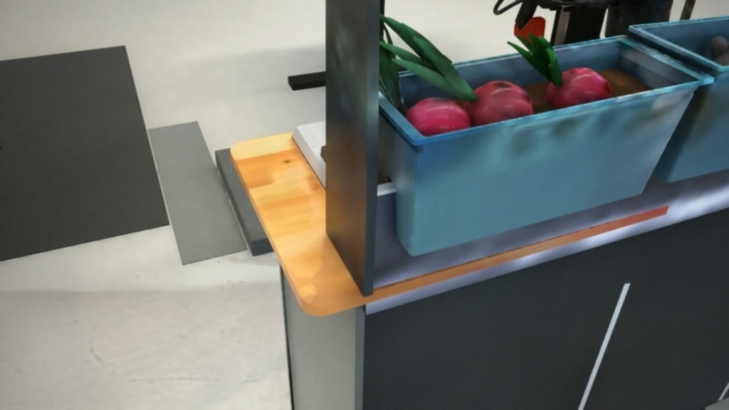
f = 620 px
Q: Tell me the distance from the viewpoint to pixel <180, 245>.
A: 1.45m
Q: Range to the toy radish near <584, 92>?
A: 0.48m
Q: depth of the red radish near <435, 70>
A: 0.46m
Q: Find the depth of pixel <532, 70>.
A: 0.53m
